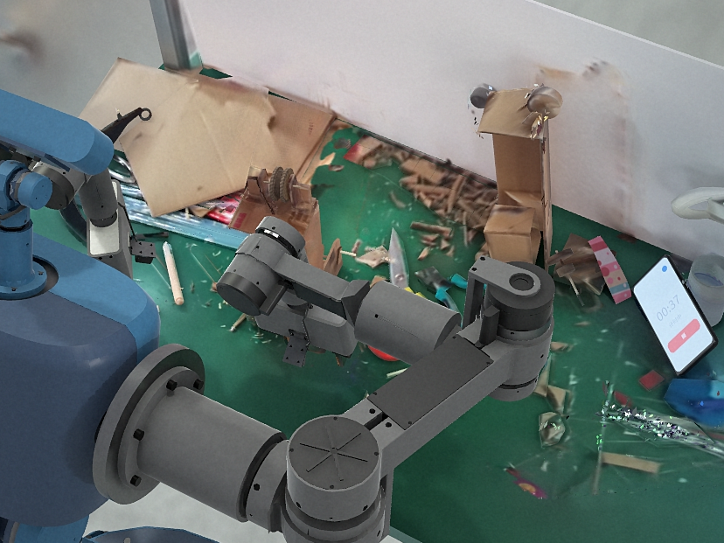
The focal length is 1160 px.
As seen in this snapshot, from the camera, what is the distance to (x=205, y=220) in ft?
6.061

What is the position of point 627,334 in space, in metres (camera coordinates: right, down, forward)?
(0.382, 0.091, 1.682)

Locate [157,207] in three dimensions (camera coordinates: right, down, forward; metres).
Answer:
(-0.327, -0.102, 1.860)

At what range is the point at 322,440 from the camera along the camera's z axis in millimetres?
1038

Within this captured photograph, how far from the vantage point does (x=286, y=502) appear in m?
1.064

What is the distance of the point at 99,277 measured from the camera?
1.188m

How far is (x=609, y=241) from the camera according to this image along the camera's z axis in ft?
5.879

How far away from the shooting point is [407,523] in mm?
1509

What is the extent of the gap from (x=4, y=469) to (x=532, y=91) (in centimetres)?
80.3

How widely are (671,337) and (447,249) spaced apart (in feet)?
1.188

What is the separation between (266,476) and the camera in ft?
3.523

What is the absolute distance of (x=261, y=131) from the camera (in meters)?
1.969

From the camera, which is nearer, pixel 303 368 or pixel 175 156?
pixel 303 368

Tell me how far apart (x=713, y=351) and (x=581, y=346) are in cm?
18.6

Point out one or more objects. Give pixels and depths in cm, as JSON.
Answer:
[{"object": "tall cardboard tower", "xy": [521, 140], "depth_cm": 164.5}, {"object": "smartphone", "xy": [692, 328], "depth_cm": 162.0}, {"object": "flat cardboard sheet", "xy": [184, 147], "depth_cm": 194.4}, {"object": "blue faceted block", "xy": [720, 397], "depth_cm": 160.5}]

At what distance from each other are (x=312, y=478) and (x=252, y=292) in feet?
1.031

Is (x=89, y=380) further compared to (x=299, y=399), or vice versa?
(x=299, y=399)

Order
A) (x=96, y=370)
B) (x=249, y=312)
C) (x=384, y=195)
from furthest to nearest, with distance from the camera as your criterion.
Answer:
(x=384, y=195), (x=249, y=312), (x=96, y=370)
